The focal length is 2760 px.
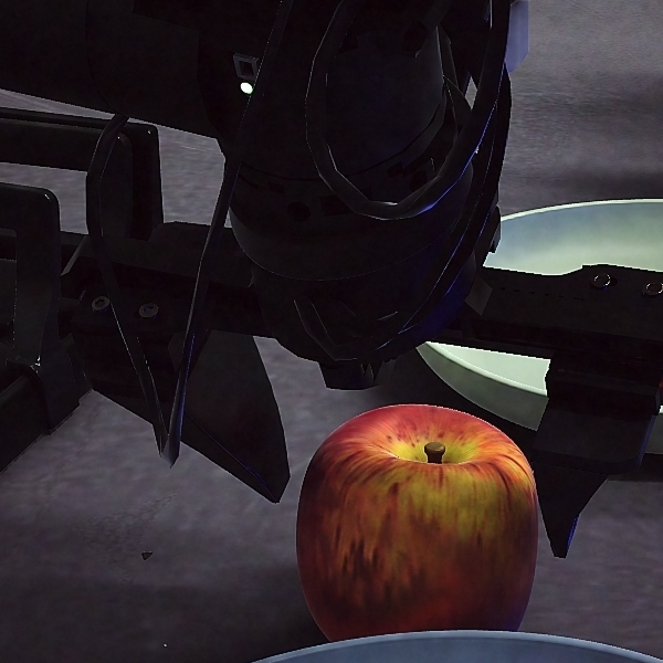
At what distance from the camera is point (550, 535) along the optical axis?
752 millimetres

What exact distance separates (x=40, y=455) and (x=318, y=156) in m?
0.325

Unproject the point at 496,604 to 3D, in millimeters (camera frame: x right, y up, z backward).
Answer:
(46, -76, -763)

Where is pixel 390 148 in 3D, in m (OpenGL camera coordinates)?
(0.014, 0.043, -0.646)

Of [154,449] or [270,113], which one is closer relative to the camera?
[270,113]

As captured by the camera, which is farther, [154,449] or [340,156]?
[154,449]

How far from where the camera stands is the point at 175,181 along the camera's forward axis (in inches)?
45.47

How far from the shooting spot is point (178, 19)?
633 mm

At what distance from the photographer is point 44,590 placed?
828 millimetres

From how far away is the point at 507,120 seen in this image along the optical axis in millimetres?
648

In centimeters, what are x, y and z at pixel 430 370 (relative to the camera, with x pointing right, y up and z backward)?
(3.5, -1.4, -97.5)

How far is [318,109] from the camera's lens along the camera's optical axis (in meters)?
0.613

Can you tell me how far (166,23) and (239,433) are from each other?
165 mm

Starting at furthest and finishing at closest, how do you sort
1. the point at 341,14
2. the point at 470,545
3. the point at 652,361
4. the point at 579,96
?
the point at 579,96 > the point at 470,545 > the point at 652,361 > the point at 341,14

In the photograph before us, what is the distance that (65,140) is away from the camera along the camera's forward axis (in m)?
0.979

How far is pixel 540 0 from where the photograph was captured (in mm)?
1397

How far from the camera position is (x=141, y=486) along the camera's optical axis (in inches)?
35.10

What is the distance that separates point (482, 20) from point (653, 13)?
2.477 feet

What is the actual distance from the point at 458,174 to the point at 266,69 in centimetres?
4.8

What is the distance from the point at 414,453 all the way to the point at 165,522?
11.8 cm

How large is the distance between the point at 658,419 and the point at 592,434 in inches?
7.36

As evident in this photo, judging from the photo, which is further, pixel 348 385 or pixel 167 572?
pixel 167 572

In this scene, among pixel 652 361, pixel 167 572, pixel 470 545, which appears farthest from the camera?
pixel 167 572
